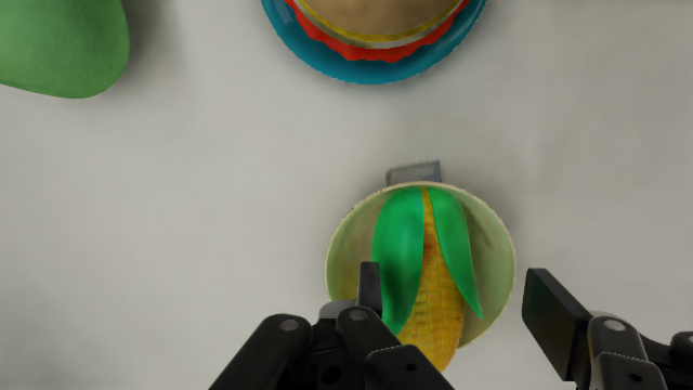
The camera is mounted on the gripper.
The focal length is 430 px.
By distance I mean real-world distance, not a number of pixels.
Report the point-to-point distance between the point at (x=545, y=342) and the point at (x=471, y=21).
12.8 cm
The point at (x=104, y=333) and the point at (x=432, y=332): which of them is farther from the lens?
the point at (x=104, y=333)
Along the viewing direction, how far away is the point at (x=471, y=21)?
18.1 cm
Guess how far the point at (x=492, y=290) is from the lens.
19.5 cm
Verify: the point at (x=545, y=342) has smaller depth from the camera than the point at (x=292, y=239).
yes
